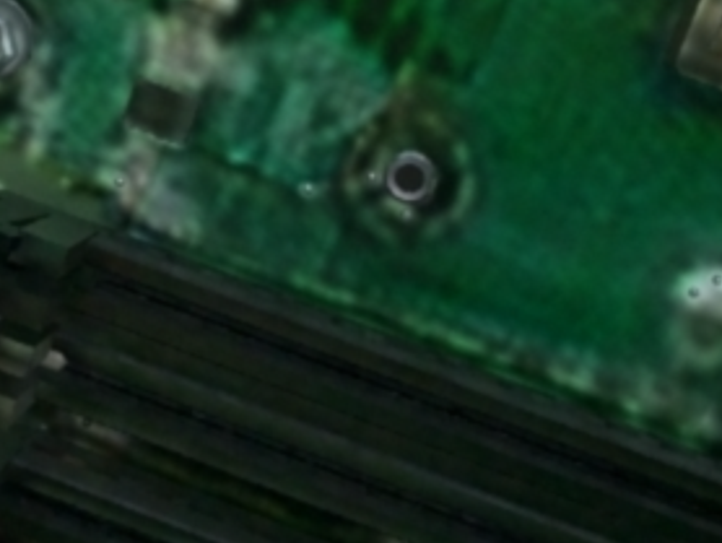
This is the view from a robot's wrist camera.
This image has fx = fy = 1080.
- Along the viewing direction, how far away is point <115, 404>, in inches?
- Approximately 3.7 inches.
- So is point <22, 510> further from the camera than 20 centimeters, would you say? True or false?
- false
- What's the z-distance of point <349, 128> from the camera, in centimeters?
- Point <349, 128> sits about 9.5 centimeters away.
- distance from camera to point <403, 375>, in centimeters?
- 9.3 centimeters from the camera.
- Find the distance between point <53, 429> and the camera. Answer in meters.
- Roughly 0.101 meters.
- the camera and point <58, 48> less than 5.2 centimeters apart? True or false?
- false
